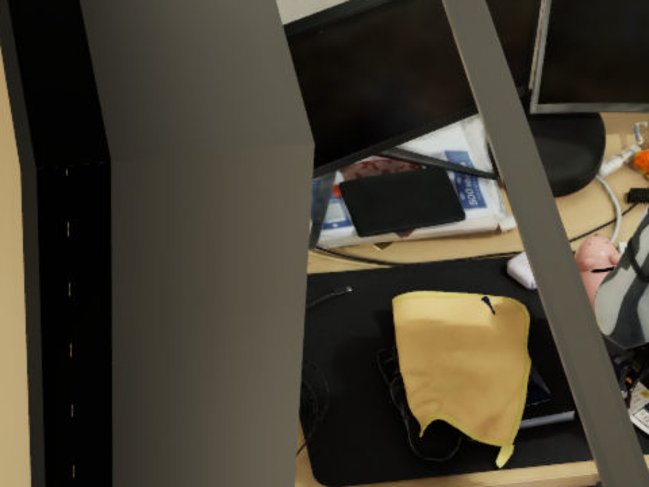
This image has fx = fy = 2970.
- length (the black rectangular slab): 0.5ft
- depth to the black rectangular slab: 14.3ft
